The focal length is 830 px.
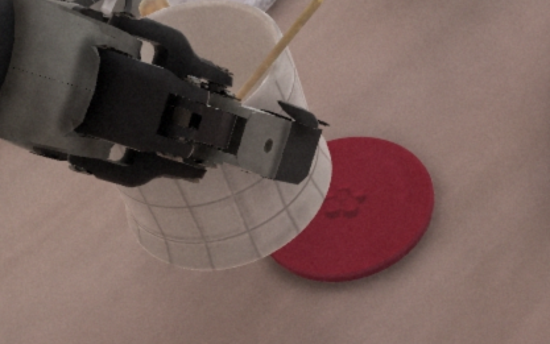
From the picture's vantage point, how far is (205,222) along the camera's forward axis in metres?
0.309

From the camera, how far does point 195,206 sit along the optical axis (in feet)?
0.993

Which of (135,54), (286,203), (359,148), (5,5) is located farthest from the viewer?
(359,148)

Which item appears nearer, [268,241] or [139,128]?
[139,128]

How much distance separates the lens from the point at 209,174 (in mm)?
292

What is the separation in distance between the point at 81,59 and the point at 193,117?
0.128 feet

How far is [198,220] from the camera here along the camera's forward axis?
12.14 inches

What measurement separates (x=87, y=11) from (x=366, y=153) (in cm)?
15.7

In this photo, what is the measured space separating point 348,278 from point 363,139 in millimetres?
84

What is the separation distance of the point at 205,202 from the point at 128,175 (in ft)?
0.177

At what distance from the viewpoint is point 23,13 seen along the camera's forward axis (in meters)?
0.214

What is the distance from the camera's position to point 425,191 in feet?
1.272

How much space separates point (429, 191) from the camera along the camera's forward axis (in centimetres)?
38.7

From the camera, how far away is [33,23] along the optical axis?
0.698 ft

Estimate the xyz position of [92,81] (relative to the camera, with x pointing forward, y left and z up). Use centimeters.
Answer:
(22.3, 4.8, 2.4)

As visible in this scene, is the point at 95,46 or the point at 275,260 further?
the point at 275,260

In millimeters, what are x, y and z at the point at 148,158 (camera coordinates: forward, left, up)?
(253, 38, 4)
